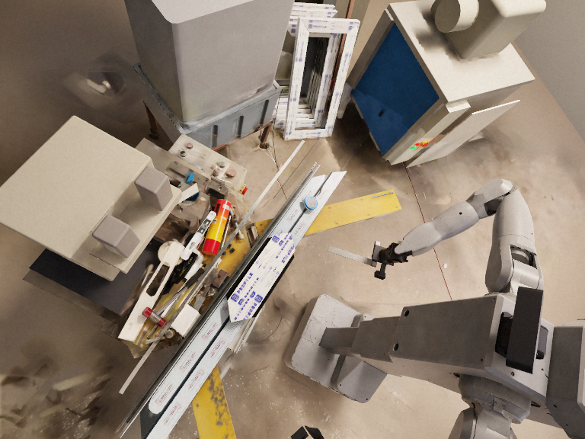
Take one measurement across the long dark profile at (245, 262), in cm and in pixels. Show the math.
True size ≈ 126.8 cm
Edge pixels: (126, 422), (319, 164)
Size in pixels = √((319 - 126)² + (422 - 164)²) = 322 px
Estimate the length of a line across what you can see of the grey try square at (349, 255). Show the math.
True size ≈ 23.8 cm
Edge pixels: (328, 248), (376, 264)
Size in pixels = √((376 - 328)² + (264 - 248)²) = 51 px
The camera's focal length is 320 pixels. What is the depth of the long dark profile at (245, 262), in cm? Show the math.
Distance from the camera = focal length · true size / size in pixels = 320 · 126.8 / 322 = 126.0 cm
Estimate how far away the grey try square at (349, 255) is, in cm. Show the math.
Distance from the camera = focal length · true size / size in pixels = 320 · 23.8 / 51 = 149.3 cm
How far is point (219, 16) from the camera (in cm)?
124.0
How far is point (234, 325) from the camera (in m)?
1.268
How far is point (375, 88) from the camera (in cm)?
247.3
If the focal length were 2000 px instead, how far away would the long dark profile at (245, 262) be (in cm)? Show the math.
Distance from the camera = focal length · true size / size in pixels = 2000 · 126.8 / 322 = 787.6 cm
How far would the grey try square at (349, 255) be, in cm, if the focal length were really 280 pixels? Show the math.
Distance from the camera = focal length · true size / size in pixels = 280 · 23.8 / 51 = 130.7 cm
